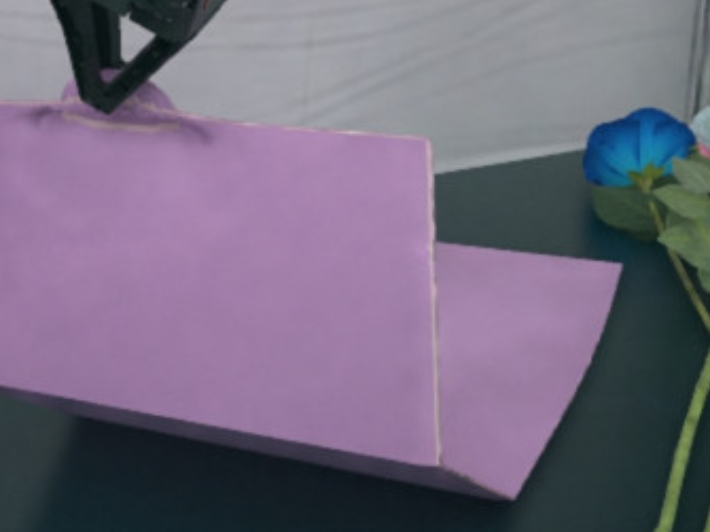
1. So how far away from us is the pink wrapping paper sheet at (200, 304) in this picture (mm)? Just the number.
536
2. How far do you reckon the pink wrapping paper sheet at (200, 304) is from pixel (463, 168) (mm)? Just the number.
579
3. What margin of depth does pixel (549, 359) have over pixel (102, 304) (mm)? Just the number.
226
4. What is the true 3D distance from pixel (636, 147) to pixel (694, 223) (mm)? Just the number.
125
